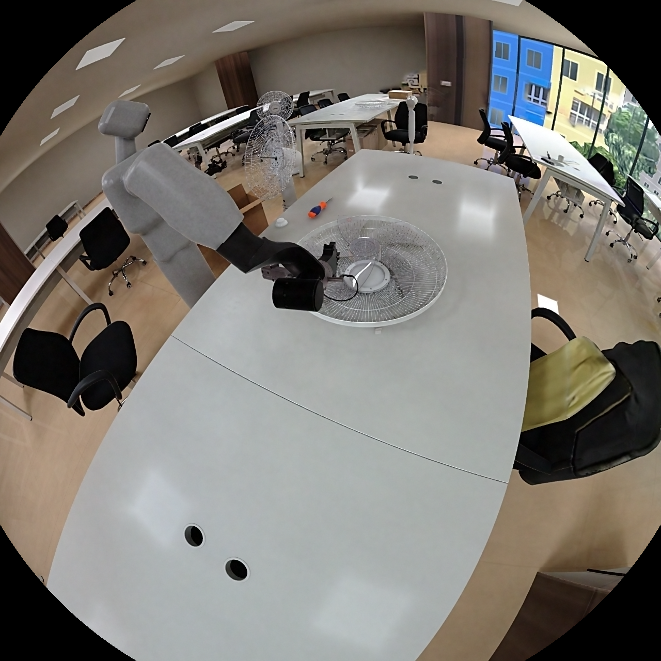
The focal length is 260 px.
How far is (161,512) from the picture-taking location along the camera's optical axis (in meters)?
0.435

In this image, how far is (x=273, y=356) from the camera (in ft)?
2.132

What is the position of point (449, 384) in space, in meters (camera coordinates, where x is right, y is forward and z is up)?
(0.269, 0.547, -0.122)

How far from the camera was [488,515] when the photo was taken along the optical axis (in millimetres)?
370

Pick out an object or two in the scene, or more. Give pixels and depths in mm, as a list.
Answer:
- white fan stand (285, 160): 1098 mm
- black swivel chair (110, 376): 886 mm

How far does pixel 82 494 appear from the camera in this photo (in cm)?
44.1

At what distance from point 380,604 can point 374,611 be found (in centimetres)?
2.1

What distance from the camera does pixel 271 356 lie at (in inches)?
25.57

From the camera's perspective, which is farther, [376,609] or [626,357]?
[626,357]

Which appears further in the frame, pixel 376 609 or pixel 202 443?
pixel 202 443

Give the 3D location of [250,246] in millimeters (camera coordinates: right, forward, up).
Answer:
(-118, 364, 124)

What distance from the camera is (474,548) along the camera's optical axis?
13.22 inches

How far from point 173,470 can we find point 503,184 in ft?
6.078

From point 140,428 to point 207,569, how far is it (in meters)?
0.415

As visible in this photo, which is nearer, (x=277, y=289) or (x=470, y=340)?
(x=277, y=289)

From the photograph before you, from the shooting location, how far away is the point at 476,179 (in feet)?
3.628

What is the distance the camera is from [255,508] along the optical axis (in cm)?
44.3

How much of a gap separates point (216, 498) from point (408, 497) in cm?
40.5
